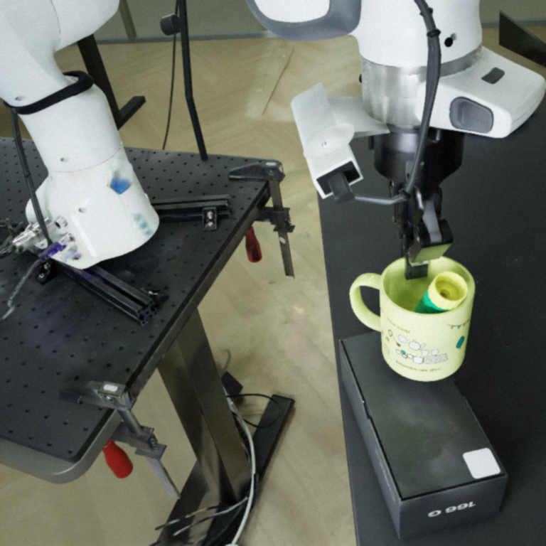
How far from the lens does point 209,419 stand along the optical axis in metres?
1.088

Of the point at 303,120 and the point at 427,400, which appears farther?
the point at 427,400

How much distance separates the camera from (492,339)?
70.6 centimetres

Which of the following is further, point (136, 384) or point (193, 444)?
point (193, 444)

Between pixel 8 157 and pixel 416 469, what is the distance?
1.105 m

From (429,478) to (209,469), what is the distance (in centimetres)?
81.6

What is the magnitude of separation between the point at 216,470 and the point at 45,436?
2.076 ft

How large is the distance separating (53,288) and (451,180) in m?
0.689

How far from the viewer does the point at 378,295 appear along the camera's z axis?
0.792 meters

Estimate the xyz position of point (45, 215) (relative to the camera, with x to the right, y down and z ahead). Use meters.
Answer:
(-0.337, -0.085, 0.825)

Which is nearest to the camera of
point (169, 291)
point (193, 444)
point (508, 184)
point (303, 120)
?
point (303, 120)

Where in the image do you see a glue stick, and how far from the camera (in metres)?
(441, 297), 0.479 metres

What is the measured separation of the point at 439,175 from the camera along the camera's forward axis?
44.7 cm

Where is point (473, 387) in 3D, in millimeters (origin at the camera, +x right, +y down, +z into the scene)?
(237, 135, 658)

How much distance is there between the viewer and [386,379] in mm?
591

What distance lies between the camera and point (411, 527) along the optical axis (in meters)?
0.527

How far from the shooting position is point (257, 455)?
1.415 metres

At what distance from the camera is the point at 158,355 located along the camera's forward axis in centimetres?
75.3

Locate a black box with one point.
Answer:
(430, 509)
